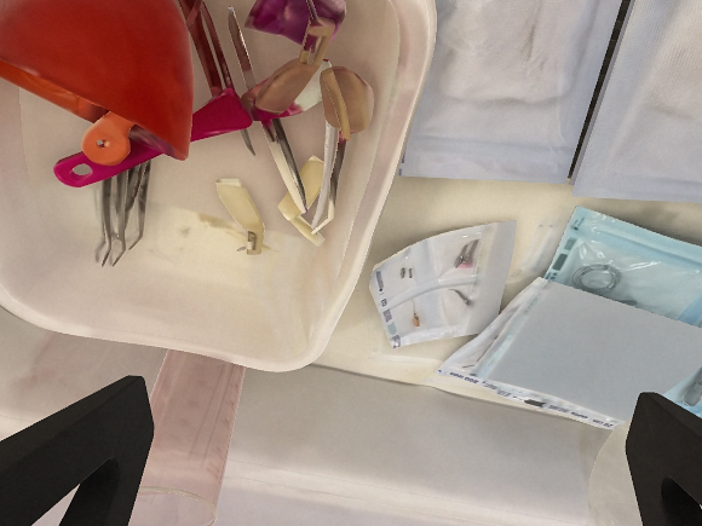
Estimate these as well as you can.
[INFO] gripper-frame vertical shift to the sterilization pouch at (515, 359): Down 23 cm.
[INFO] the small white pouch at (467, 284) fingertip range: 34 cm.
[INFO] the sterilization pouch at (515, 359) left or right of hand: Right.
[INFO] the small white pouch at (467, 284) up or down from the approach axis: Down.
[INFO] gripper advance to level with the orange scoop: 23 cm.
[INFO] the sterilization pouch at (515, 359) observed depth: 50 cm.
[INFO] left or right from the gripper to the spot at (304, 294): Left.
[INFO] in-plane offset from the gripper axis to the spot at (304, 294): Left 6 cm, down 15 cm.
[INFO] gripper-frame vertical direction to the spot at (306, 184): Down.
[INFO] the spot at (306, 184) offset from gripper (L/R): Left 5 cm.
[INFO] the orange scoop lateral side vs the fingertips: Left.
